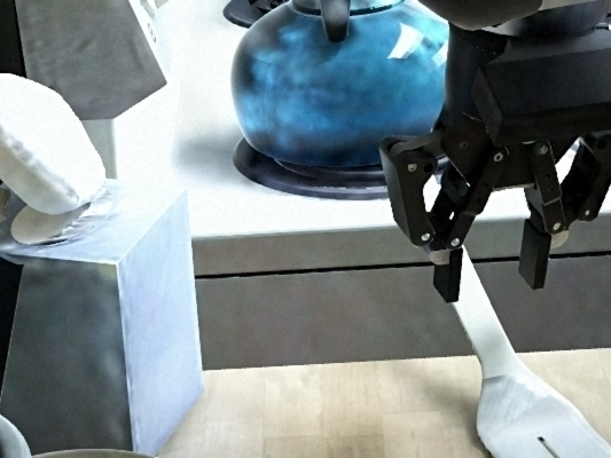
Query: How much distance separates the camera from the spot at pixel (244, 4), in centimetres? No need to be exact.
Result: 185
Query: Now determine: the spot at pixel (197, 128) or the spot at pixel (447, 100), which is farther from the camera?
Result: spot at pixel (197, 128)
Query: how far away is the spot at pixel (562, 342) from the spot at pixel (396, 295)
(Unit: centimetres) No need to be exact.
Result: 13
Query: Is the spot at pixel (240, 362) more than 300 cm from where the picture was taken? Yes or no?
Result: no
